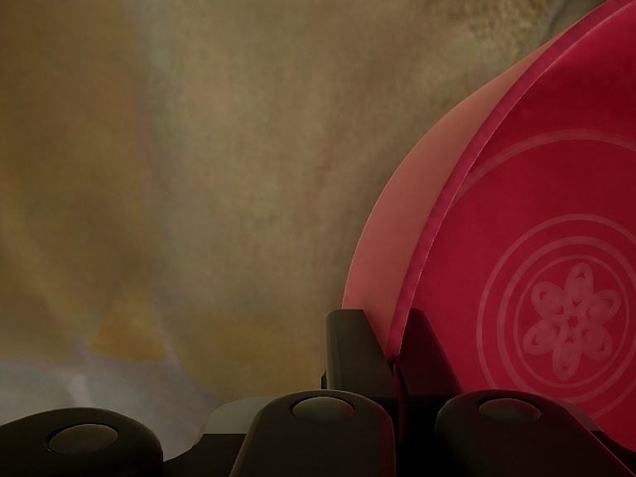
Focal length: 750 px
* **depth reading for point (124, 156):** 15.5 cm
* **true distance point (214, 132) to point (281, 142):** 1.3 cm
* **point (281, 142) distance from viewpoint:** 15.2 cm
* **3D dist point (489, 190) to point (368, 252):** 3.7 cm
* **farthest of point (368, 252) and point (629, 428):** point (629, 428)
